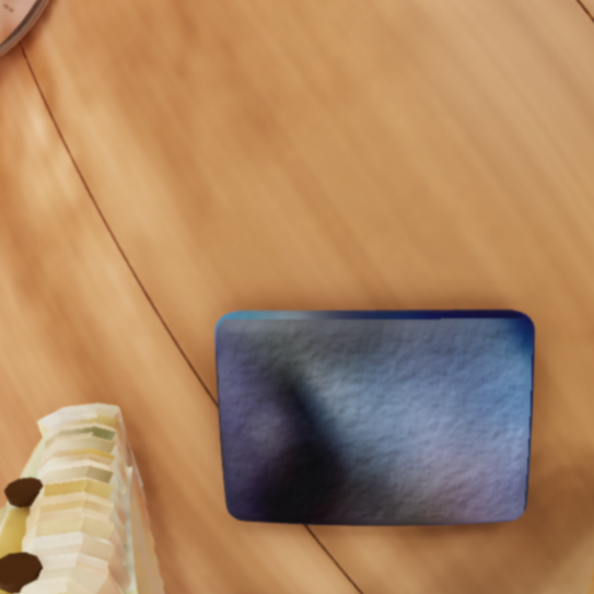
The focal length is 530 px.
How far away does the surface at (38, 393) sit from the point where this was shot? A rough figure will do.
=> 16 cm
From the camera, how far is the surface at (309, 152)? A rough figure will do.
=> 14 cm
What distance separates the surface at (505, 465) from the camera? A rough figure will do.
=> 12 cm
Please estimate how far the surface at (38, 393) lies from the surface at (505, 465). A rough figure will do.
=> 14 cm
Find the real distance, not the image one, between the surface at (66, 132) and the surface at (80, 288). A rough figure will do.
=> 5 cm
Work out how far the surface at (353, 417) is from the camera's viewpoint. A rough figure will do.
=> 12 cm
